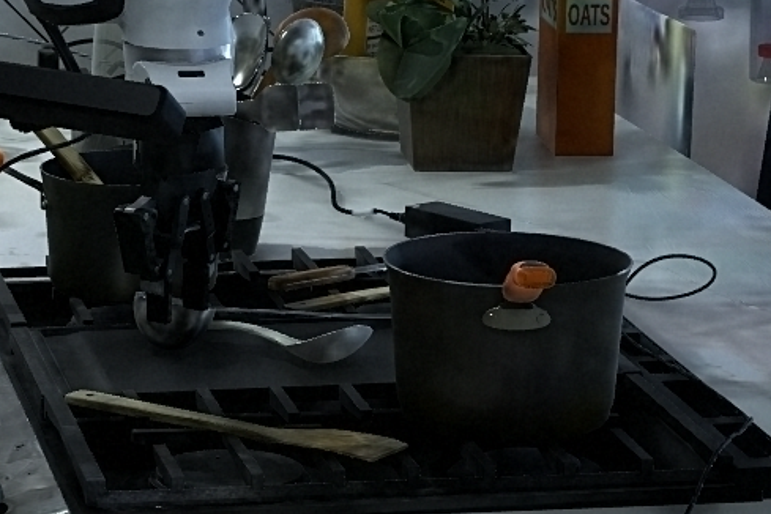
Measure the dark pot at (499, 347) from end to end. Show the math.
Real size ≈ 17.5 cm
Opposite edges: (392, 336), (621, 336)
Size in pixels = 621 - 392 = 229 px
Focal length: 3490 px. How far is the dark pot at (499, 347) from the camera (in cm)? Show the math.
Depth = focal length · real size / size in pixels = 3490 · 17.5 / 229 = 266.7 cm
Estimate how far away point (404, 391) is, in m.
2.689
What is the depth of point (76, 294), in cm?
309.5
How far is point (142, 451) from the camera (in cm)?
281.0
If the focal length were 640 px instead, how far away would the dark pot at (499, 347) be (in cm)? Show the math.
Depth = focal length · real size / size in pixels = 640 · 17.5 / 229 = 48.9 cm
